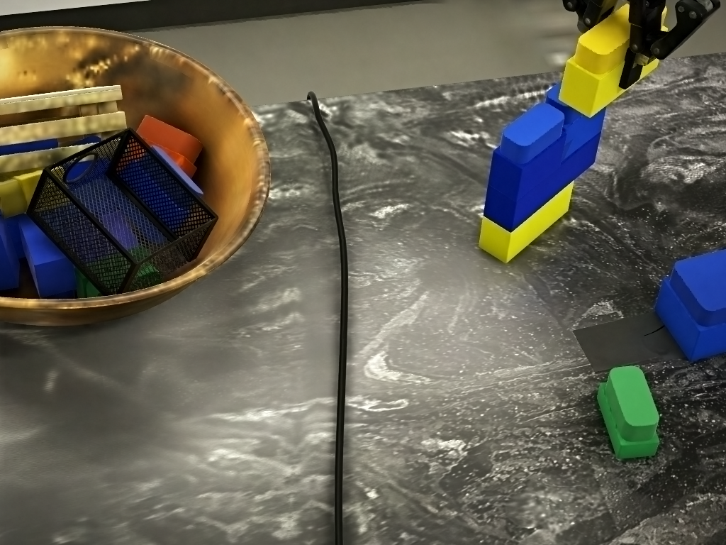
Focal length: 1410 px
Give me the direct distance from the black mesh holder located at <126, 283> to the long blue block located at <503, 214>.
330 mm
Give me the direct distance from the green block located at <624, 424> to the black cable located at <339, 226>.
317 mm
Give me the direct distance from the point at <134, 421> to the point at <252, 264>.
194 mm
